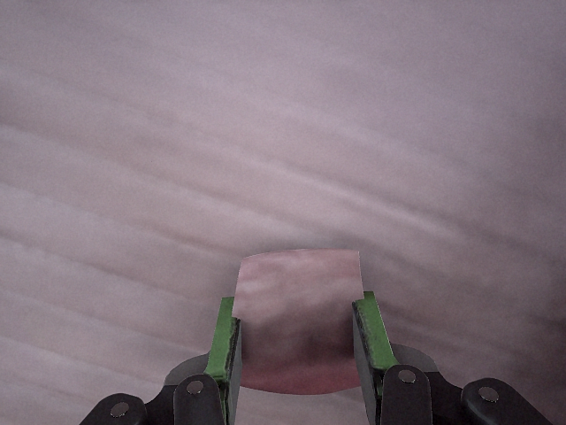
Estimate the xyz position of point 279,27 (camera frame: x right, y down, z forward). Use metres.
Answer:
(-0.001, -0.068, 0.147)

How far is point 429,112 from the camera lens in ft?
0.501

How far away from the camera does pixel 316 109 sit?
15.4 centimetres

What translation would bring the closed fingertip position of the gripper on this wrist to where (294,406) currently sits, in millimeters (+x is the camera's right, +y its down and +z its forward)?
(0, 50, 32)

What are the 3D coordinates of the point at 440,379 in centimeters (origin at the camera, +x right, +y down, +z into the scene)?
(4.4, 4.6, 11.1)

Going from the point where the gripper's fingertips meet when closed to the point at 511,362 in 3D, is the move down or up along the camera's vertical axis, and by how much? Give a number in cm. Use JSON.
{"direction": "down", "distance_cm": 2.8}

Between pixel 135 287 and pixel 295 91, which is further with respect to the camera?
pixel 135 287

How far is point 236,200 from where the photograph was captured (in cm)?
16.3

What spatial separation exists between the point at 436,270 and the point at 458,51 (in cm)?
8.6

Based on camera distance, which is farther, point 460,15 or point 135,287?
point 135,287

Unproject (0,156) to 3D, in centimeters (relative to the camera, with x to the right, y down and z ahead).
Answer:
(-11.2, -2.2, 15.9)

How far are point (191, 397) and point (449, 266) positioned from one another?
0.381ft

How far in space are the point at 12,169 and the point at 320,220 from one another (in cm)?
12.5

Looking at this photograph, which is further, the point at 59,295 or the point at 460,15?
the point at 59,295

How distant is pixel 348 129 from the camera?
0.509 feet

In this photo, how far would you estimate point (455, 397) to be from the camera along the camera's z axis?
10.6 cm

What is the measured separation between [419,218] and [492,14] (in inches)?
3.08

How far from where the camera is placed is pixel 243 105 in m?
0.153

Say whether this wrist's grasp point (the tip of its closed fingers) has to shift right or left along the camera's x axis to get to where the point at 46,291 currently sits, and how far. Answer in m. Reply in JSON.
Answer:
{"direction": "left", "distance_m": 0.107}

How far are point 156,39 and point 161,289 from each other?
0.100 metres

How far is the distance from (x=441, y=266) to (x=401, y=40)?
9.1cm

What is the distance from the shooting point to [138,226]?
16.6 cm

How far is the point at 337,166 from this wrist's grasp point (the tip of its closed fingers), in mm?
60

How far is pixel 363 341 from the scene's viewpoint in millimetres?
124

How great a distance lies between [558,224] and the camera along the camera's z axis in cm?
16.3
